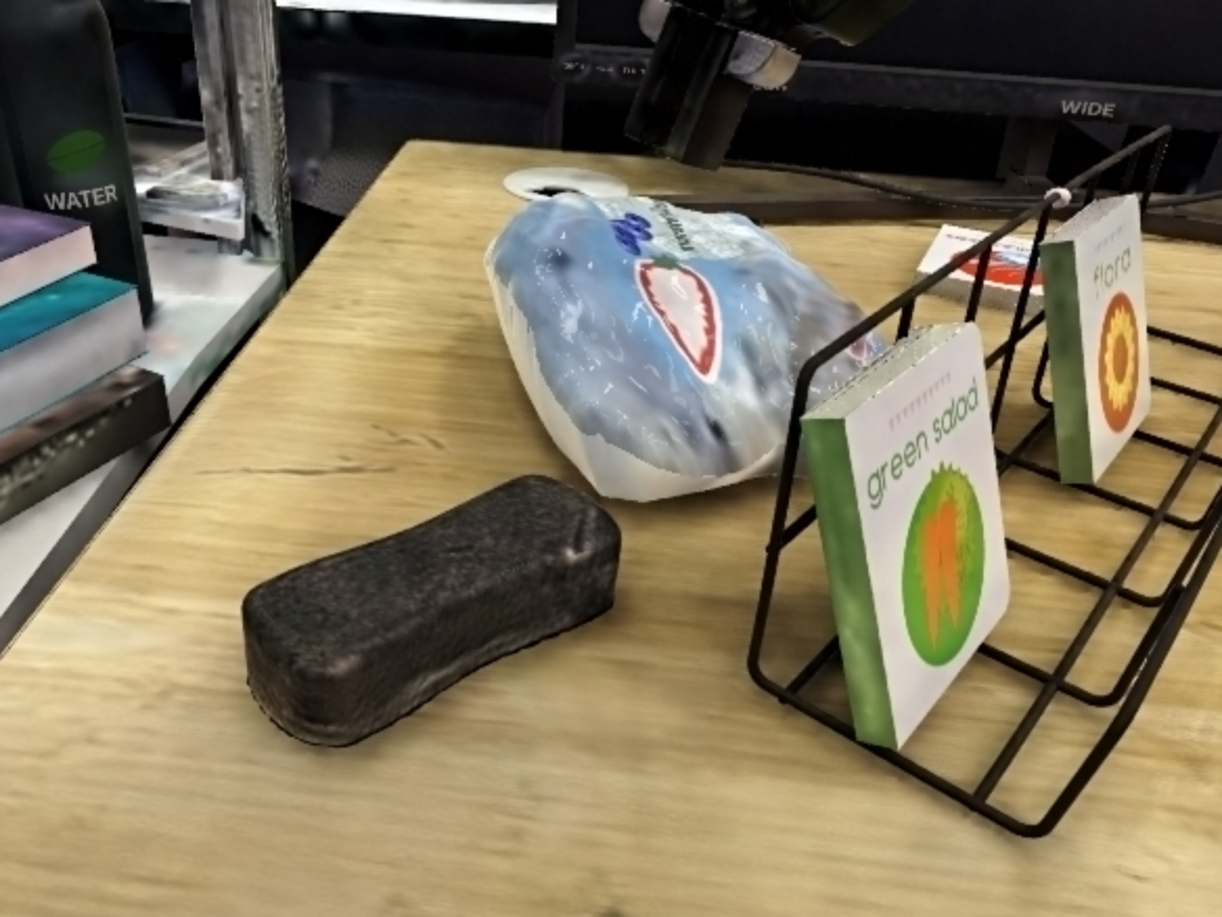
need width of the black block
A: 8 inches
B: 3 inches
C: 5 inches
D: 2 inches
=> D: 2 inches
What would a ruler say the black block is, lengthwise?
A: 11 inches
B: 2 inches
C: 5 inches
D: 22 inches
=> C: 5 inches
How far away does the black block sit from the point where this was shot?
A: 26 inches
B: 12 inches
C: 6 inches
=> B: 12 inches
